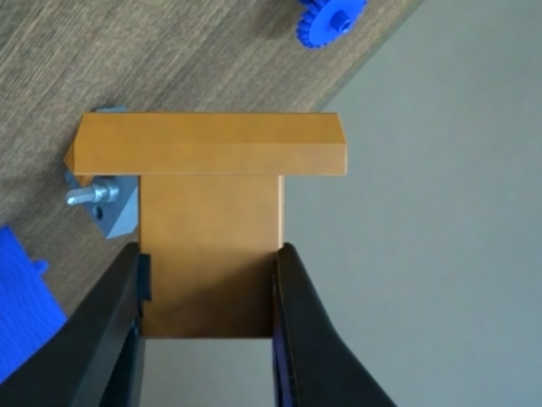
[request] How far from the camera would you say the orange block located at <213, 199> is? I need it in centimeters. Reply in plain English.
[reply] The camera is 13.5cm from the orange block located at <213, 199>.
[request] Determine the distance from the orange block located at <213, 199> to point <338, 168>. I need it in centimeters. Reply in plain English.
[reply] Just about 2.4cm.
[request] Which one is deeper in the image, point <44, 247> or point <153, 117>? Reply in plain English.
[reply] point <44, 247>
